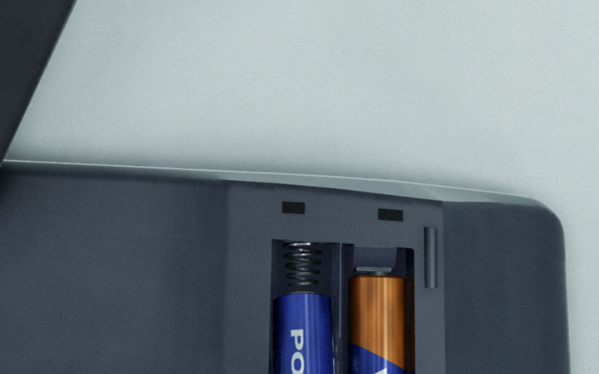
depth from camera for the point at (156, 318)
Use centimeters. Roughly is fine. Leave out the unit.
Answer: 12
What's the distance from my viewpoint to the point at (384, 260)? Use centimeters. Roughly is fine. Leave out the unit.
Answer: 13
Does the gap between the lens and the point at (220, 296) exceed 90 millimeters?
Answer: Yes.
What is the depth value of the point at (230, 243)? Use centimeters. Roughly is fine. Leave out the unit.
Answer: 13
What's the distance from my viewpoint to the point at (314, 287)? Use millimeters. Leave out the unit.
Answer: 135
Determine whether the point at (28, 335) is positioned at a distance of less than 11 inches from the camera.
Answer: Yes.
